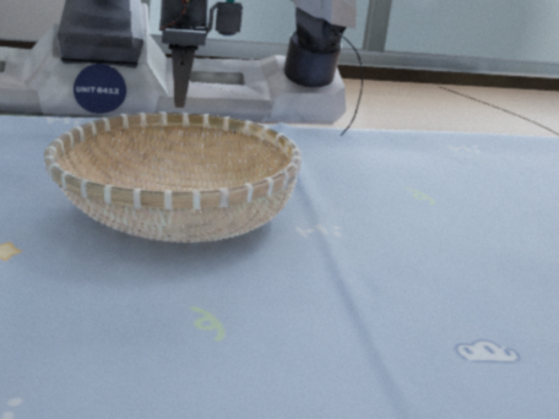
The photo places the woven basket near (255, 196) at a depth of 74 cm.
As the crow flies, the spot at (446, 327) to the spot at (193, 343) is 23 cm.
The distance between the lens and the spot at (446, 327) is 70 cm.
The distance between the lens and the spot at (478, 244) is 87 cm.
